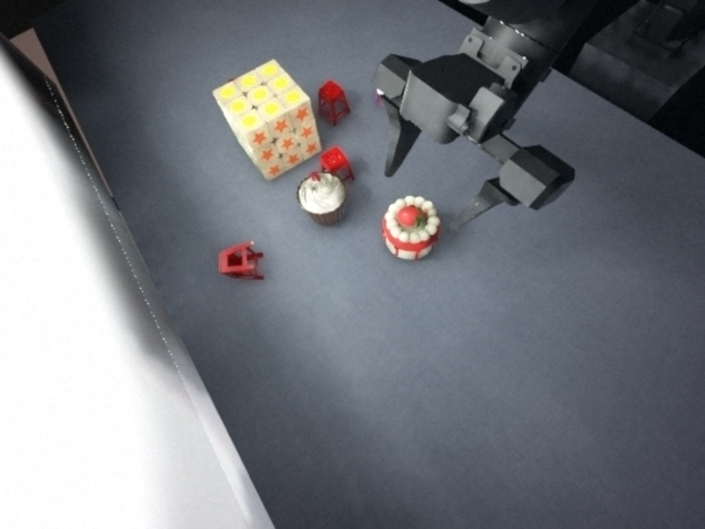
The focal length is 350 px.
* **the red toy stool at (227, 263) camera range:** 0.385m
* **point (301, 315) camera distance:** 0.385m
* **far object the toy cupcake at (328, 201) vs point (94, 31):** point (94, 31)
